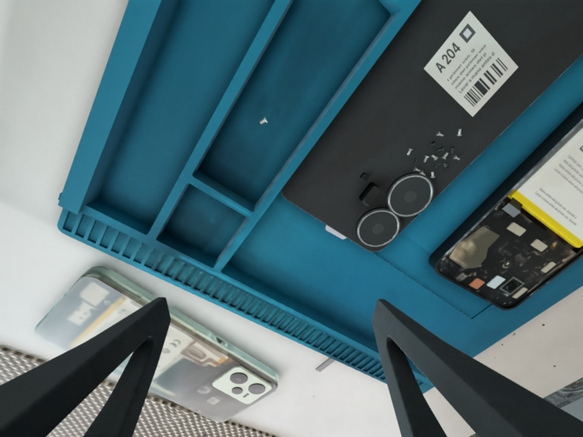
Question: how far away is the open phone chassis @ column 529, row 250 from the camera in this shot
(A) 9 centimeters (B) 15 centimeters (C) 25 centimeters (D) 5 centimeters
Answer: (B) 15 centimeters

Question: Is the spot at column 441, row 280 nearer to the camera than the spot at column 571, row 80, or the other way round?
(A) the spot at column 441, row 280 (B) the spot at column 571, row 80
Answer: (B) the spot at column 571, row 80

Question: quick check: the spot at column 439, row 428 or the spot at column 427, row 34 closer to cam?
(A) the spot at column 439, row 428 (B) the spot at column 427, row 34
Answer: (A) the spot at column 439, row 428

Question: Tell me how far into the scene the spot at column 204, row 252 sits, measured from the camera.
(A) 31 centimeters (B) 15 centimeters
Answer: (B) 15 centimeters

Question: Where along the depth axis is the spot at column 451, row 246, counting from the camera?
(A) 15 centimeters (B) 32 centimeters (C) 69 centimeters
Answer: (A) 15 centimeters

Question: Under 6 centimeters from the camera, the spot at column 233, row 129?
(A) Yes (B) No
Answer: (B) No

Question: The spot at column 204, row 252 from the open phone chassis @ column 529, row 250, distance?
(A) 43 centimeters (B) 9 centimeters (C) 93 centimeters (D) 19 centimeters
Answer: (D) 19 centimeters

